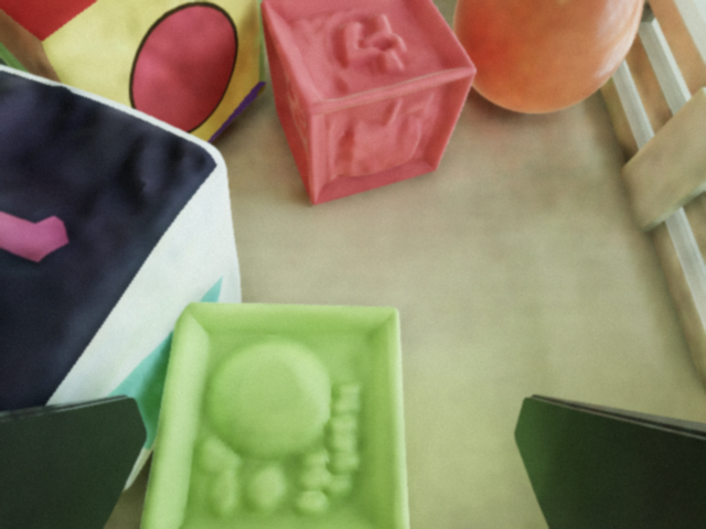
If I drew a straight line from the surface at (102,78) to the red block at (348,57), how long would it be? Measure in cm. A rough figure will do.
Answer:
They're about 7 centimetres apart.
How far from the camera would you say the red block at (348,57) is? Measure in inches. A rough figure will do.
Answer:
The camera is 6 inches from the red block at (348,57).
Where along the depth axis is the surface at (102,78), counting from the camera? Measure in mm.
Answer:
Maybe 126 millimetres.
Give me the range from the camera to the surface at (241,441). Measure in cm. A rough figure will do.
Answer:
Its depth is about 10 centimetres.
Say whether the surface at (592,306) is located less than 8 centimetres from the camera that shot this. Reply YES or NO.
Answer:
NO
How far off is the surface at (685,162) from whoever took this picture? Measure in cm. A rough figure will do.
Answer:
16 centimetres.
